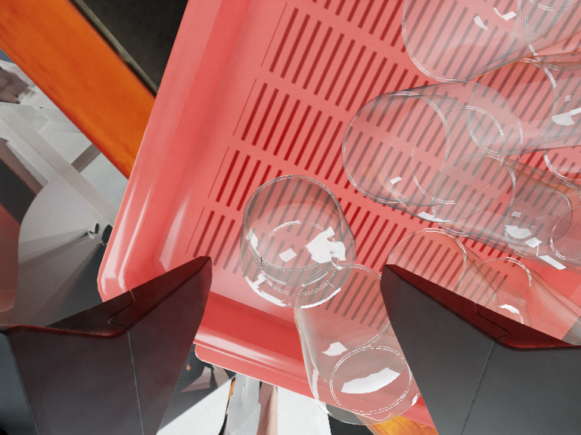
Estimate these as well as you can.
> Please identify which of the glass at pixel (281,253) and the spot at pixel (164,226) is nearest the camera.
The glass at pixel (281,253)
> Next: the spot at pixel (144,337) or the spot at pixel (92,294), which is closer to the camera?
The spot at pixel (144,337)
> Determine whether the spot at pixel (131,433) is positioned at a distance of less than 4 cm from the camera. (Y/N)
N
